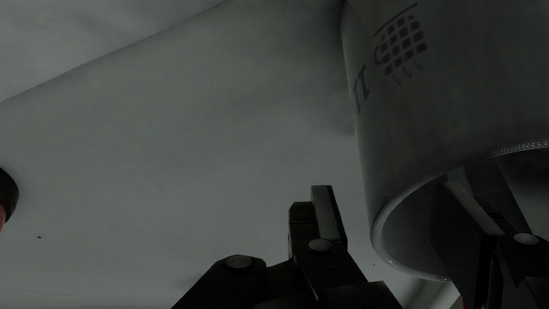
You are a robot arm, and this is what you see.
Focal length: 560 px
In the actual world, pixel (437,266) is how far from pixel (43,69)?
174 millimeters.
Can you estimate how far pixel (25,89) is from pixel (432,78)?
173 millimeters.
Any idea how far pixel (110,132) is from pixel (471,112)?
186 millimeters.
Give me the depth of pixel (432,78).
154 millimeters.
Check whether pixel (149,230) lies at a greater depth than pixel (25,89).
Yes.
Is pixel (437,266) or pixel (471,112) the nearer one?
Pixel (471,112).
what depth is pixel (110,132) at
274 millimeters.
